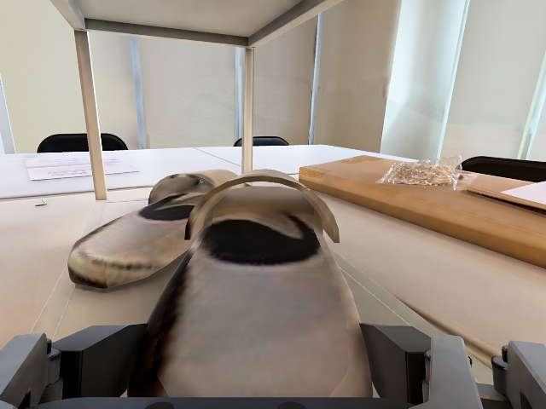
- Please tell me the depth of the white printed paper near x=54, y=164 as seen from the camera. Tell me briefly.
- Roughly 1092 mm.
- In three-dimensional space, how far apart are point x=123, y=226 and the brown cardboard box near x=467, y=221? Tell me briefly.
- Around 555 mm.
- The slipper near x=260, y=287 — depth? Tell me briefly.
- Somewhere near 141 mm.
